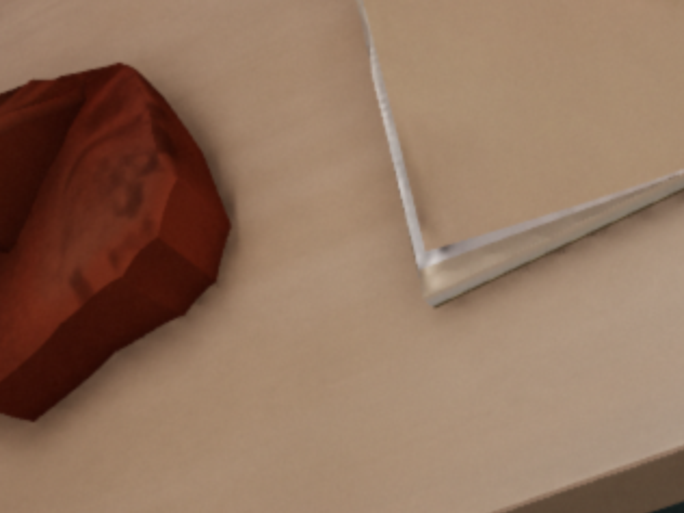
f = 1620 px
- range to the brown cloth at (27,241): 43 cm
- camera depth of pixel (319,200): 42 cm
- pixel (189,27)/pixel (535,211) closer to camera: Pixel (535,211)
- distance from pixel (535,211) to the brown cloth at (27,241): 14 cm
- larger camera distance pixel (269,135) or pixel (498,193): Pixel (269,135)
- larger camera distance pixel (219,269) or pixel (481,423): Pixel (219,269)
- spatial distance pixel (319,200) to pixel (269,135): 3 cm
